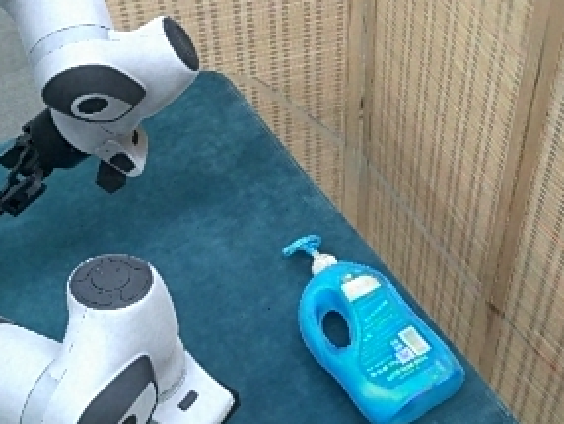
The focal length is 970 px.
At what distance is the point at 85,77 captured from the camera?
3.263 ft

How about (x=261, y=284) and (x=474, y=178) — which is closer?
(x=261, y=284)

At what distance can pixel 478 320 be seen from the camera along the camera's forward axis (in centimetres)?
170.7

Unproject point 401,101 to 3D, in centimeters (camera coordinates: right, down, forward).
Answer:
(21.4, -19.8, 173.1)

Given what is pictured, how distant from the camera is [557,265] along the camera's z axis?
1422mm

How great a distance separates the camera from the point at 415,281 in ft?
6.40

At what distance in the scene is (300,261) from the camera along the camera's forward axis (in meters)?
1.32

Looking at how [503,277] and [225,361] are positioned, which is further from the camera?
[503,277]

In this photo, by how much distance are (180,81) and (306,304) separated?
0.33 m

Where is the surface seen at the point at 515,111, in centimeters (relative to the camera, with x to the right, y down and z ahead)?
(33.0, -14.2, 135.1)

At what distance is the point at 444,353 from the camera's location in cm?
113.7

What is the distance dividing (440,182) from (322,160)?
374mm

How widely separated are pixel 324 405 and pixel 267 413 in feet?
0.23

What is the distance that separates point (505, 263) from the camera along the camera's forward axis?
154.2 centimetres

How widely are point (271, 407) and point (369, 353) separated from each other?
13.9 cm

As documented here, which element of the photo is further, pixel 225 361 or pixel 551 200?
pixel 551 200

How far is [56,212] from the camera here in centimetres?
141.1

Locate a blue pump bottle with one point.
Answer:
[393,377]
